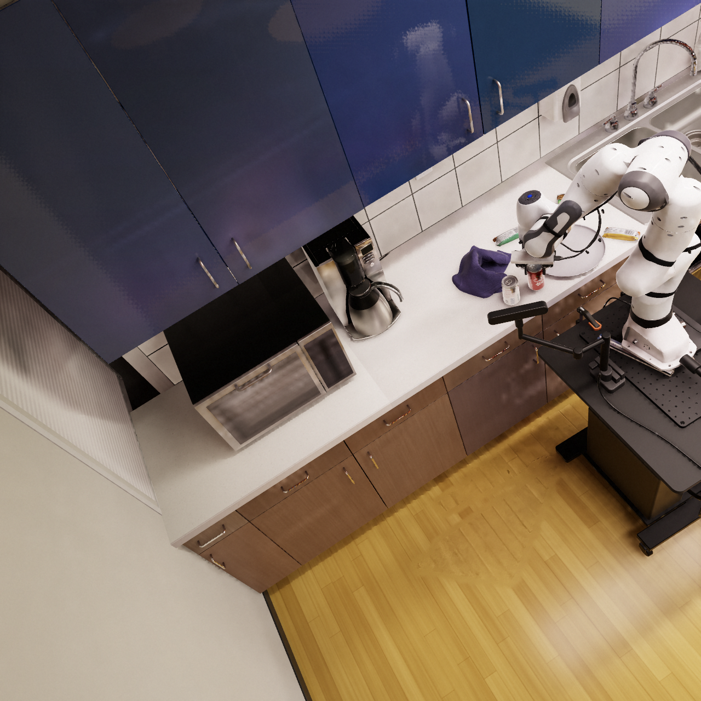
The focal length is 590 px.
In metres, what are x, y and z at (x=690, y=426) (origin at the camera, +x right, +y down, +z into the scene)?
(1.015, 0.228, 1.750)

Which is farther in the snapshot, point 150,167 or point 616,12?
point 616,12

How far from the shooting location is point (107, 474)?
5.882 ft

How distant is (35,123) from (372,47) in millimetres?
793

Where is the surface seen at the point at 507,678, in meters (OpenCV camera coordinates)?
(0.587, 1.221, 2.186)

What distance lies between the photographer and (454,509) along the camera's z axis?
2616 mm

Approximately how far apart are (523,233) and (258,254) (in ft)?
2.761

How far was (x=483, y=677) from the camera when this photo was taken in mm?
2210

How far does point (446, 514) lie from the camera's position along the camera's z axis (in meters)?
2.613

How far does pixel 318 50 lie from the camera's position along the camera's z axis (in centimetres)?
139.2

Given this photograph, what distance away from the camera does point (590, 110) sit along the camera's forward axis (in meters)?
2.462

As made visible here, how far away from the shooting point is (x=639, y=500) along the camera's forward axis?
222.6 cm

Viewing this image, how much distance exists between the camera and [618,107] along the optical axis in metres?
2.522

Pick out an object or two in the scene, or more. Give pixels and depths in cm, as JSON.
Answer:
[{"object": "cupboard door", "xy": [404, 52], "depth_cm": 149.9}, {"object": "low door", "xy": [331, 493], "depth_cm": 227.3}]

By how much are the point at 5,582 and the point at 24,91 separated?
3.130 ft

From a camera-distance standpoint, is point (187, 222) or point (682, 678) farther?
point (682, 678)

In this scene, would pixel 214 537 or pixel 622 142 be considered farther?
pixel 622 142

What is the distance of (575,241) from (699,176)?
627 mm
